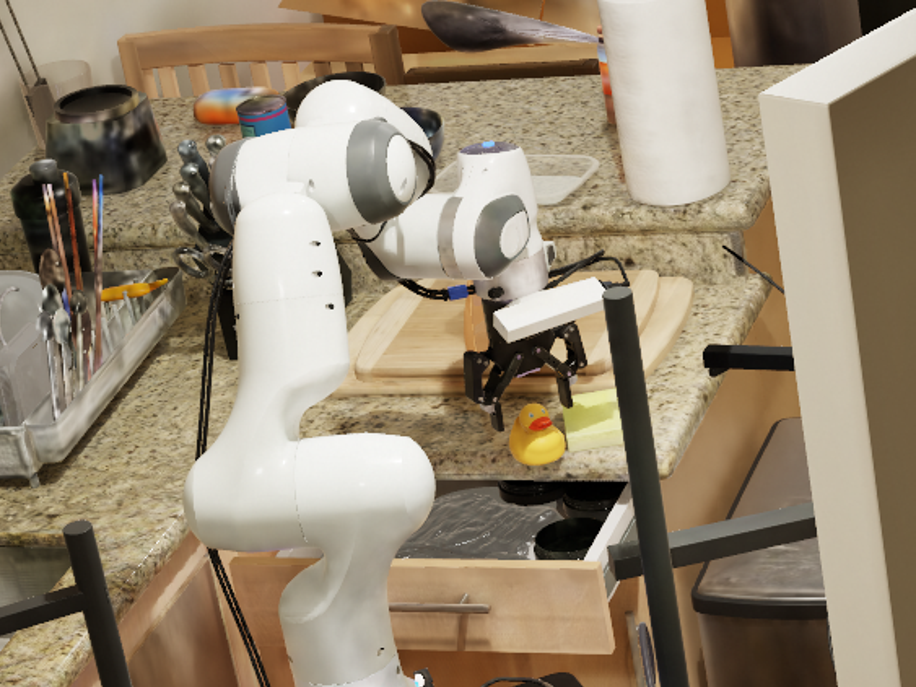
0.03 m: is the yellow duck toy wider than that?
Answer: Yes
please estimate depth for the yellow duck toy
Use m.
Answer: About 3.80 m
